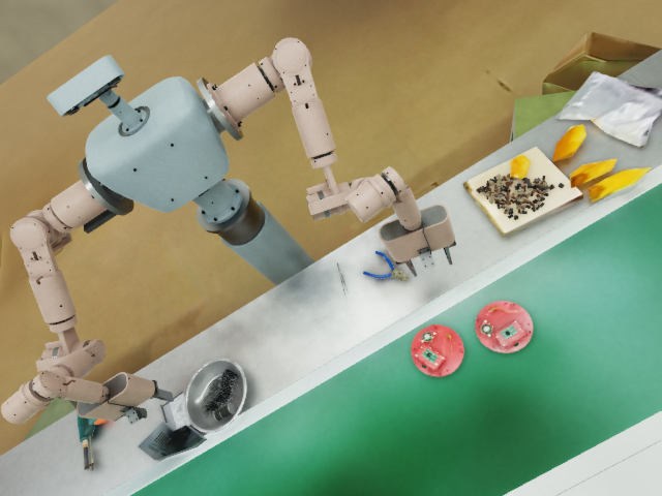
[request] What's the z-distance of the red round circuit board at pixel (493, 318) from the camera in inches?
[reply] 41.1
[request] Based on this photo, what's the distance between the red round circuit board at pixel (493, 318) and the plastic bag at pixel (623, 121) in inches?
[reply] 24.7
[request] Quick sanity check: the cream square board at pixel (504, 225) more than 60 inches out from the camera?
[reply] No
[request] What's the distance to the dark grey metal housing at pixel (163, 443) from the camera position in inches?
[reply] 47.1
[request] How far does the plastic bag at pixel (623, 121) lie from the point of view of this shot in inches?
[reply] 44.7
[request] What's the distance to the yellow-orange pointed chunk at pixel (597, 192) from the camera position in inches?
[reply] 42.2
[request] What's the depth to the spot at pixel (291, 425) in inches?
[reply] 43.9
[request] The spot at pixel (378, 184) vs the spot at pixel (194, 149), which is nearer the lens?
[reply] spot at pixel (378, 184)
